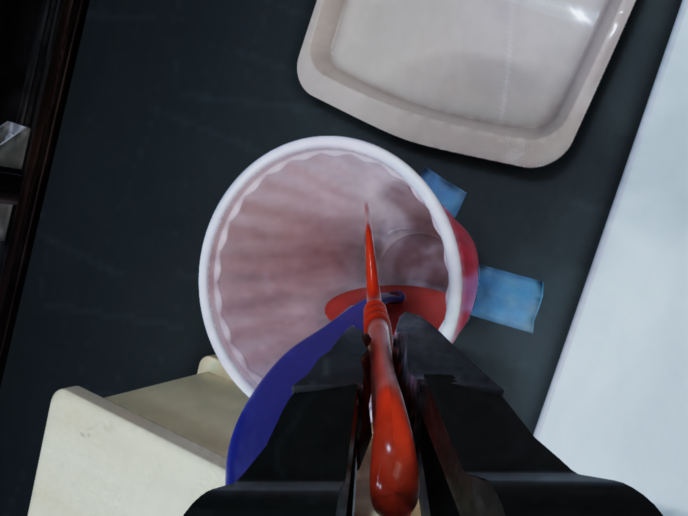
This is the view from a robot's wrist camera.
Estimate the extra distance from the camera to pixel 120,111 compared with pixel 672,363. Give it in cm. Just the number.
14.0
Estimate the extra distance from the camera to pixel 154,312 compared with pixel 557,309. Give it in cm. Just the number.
10.0
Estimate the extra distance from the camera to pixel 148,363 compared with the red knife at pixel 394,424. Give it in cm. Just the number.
28.3
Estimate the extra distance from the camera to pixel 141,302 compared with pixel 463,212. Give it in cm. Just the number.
8.5
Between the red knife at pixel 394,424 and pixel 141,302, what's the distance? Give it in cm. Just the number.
31.6
